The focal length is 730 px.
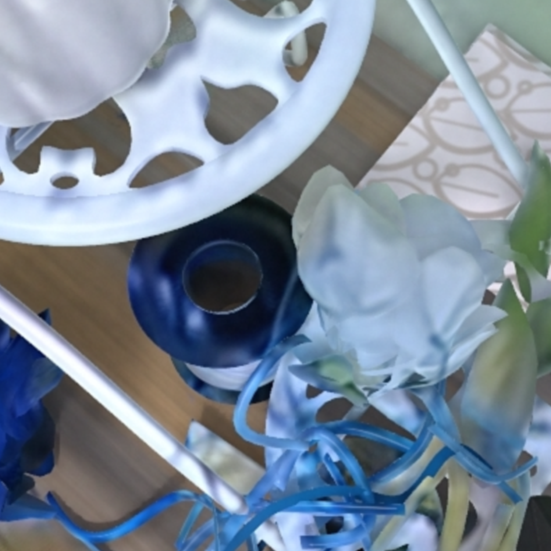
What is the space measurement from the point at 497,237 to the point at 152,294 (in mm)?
170

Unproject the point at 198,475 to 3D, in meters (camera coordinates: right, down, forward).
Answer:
(-0.033, 0.084, 0.304)

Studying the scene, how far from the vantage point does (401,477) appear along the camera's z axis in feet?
1.07

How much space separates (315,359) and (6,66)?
16.8cm

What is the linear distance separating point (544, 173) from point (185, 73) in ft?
0.62

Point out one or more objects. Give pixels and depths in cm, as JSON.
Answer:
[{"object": "thin blue ribbon", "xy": [292, 498], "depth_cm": 31.2}, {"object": "pale blue flower", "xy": [405, 336], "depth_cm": 29.2}, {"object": "white ornate metal plant stand", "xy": [180, 92], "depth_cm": 26.7}]

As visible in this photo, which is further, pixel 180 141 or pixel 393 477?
pixel 393 477

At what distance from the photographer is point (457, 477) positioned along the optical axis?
31.2 centimetres

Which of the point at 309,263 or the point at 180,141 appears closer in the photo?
the point at 180,141

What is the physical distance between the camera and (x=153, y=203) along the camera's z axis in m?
0.25

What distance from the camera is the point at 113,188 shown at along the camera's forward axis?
0.26m

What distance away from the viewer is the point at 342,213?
0.30 meters

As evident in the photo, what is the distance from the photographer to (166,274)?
329 mm

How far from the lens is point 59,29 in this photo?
0.22m

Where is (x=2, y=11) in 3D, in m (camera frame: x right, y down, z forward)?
(-0.074, -0.071, 0.207)

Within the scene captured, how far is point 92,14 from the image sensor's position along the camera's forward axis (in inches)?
8.82

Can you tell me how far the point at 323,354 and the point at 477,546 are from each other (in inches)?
4.33

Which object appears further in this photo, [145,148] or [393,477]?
[393,477]
